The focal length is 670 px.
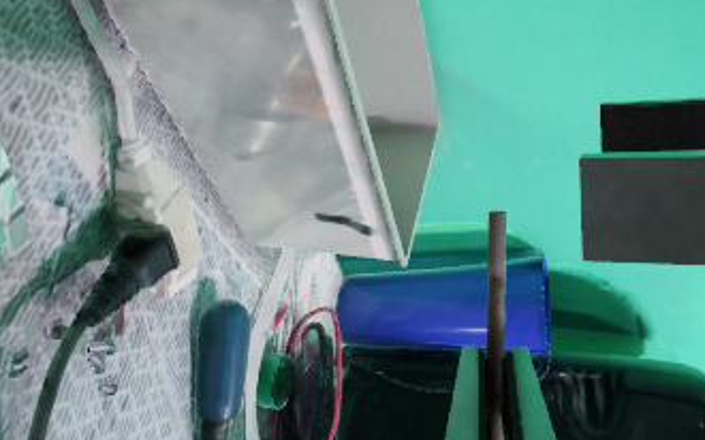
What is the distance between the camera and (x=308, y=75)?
0.846 ft

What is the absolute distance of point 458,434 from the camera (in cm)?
15.0

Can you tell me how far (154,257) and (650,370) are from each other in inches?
13.73

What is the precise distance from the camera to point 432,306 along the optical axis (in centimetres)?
47.5

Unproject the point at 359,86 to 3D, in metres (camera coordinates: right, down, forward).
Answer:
(0.005, -0.076, 0.387)

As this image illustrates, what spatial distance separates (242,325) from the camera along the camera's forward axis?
32.3 cm

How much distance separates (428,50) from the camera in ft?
1.19

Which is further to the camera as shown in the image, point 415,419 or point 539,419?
point 415,419

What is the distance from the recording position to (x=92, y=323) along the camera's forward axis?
234 mm

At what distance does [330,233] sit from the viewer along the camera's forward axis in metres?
0.34

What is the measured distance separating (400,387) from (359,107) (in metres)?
0.28

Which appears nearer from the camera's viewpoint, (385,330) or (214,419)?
(214,419)

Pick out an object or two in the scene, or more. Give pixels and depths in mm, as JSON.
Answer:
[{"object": "green plastic cap", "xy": [278, 394], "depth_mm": 407}, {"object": "white extension socket", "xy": [167, 206], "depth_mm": 271}, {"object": "blue handled screwdriver", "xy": [233, 340], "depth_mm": 321}, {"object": "white storage box", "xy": [325, 159], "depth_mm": 295}]

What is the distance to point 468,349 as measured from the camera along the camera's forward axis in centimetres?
19.0

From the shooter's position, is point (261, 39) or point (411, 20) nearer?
point (261, 39)

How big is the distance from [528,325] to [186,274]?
0.25 metres

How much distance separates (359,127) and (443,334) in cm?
24.3

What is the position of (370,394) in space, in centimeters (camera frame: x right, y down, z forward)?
(1.5, 12.7, 49.9)
